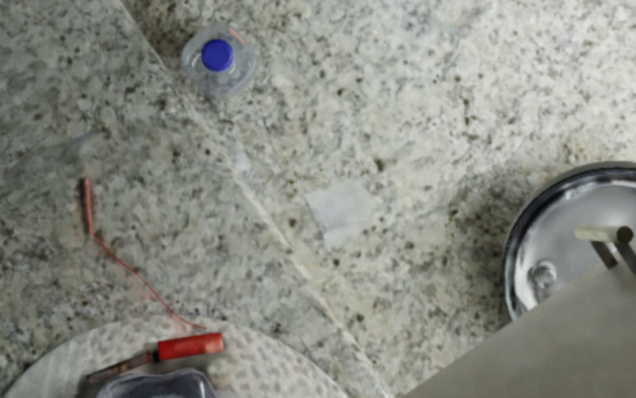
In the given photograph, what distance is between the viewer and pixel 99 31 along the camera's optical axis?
7.266 ft

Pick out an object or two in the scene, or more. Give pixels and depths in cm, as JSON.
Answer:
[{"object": "red cylinder", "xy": [202, 343], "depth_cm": 219.5}]

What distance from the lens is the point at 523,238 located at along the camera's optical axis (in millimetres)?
2246

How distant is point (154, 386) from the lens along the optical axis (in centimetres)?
218.2

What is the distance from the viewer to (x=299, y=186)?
7.656 ft

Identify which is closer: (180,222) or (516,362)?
(516,362)

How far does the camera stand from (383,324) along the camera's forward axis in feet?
7.658

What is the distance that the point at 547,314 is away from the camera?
5.367 ft

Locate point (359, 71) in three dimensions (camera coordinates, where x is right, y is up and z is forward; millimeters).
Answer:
(42, 130, 2335)

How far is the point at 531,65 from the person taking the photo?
2.338 m

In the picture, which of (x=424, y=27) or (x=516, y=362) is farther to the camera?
(x=424, y=27)

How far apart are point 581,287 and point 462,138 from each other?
69.0cm

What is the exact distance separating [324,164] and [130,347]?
287 mm

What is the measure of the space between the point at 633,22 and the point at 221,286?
20.06 inches

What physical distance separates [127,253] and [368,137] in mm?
289

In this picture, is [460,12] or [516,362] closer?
[516,362]

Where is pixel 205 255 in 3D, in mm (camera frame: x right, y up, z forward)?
(-109, -54, 2215)

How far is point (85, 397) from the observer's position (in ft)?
7.243
